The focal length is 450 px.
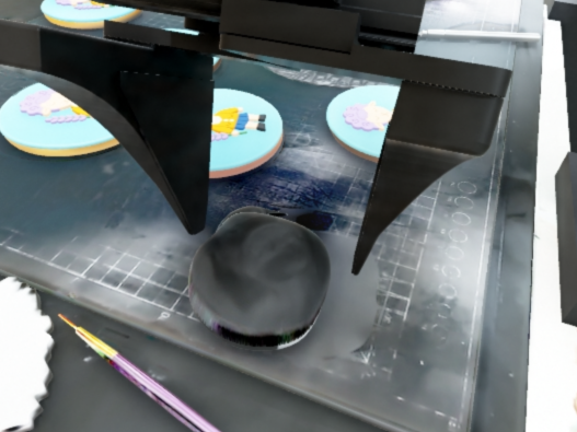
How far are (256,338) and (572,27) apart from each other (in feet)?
2.035

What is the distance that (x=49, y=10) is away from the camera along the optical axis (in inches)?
17.67

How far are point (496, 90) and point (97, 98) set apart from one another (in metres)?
0.107

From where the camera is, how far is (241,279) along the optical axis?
0.187 meters

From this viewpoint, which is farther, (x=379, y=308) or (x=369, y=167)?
(x=369, y=167)

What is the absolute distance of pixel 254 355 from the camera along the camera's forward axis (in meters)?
0.196

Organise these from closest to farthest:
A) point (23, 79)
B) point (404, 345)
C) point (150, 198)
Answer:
1. point (404, 345)
2. point (150, 198)
3. point (23, 79)

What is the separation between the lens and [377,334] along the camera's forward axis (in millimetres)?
205

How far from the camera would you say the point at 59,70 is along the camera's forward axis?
0.378 feet

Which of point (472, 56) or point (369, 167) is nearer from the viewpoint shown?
point (369, 167)

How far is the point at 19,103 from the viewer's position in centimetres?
31.8

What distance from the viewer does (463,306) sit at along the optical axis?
0.217 meters

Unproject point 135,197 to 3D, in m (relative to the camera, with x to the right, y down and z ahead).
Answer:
(-0.090, -0.011, 0.268)

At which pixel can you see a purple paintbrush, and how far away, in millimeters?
(153, 386), 182 millimeters

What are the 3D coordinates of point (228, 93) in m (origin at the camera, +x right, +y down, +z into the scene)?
(-0.045, -0.092, 0.341)

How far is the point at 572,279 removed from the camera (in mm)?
245

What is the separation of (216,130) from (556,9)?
519mm

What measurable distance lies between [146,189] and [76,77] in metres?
0.157
